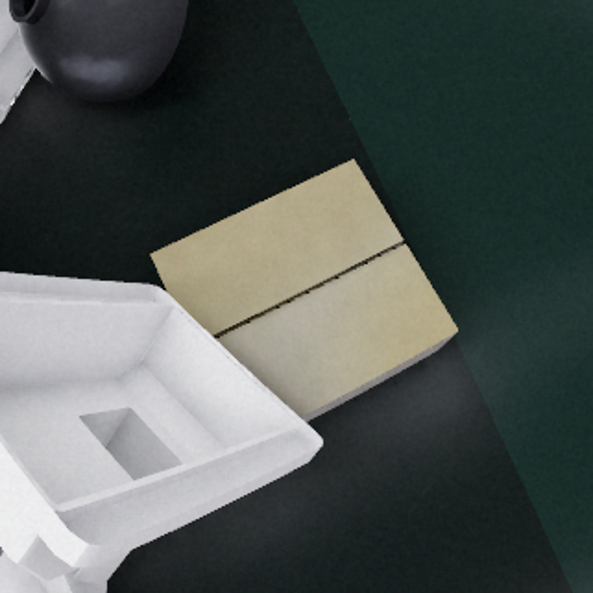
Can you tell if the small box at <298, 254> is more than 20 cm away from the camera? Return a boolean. true
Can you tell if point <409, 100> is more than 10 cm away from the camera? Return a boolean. true
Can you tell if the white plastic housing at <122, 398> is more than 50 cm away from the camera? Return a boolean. false
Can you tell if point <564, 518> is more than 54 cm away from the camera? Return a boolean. false
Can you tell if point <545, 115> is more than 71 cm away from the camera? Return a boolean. false
